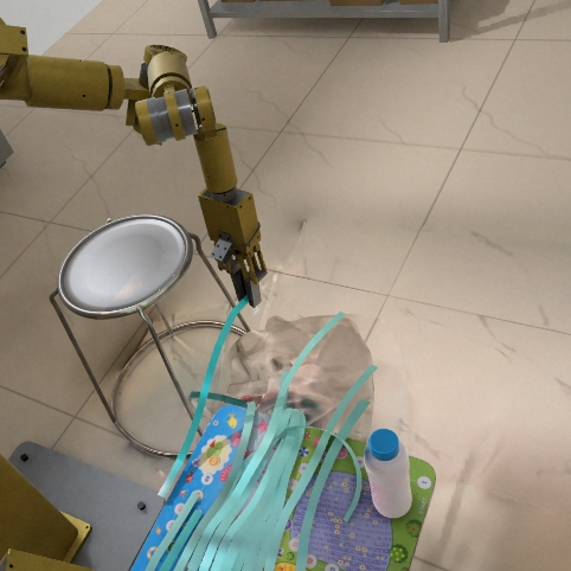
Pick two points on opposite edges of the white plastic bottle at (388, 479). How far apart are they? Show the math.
True size ≈ 5.6 cm
Opposite edges: (369, 481), (409, 477)
Size in pixels = √((409 − 369)² + (481 − 477)²) = 40 px
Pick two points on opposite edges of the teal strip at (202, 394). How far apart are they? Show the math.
True size ≈ 36.6 cm
Opposite edges: (162, 496), (240, 301)
Size in pixels = √((240 − 162)² + (496 − 301)²) = 210 px
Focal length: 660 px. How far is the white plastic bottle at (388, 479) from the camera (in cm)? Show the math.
Distance from the camera = focal length × true size / size in pixels = 660 × 5.6 / 40 = 92.4 cm
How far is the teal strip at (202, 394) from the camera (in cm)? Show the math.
Distance from the camera = focal length × true size / size in pixels = 660 × 36.6 / 210 = 115.0 cm
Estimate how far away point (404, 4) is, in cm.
238.3
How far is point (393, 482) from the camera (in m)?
0.909
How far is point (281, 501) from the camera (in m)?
1.065
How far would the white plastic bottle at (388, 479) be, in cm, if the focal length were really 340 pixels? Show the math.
Distance from the camera = focal length × true size / size in pixels = 340 × 5.6 / 40 = 47.6 cm
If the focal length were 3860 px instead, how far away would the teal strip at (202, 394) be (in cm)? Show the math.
Distance from the camera = focal length × true size / size in pixels = 3860 × 36.6 / 210 = 672.7 cm
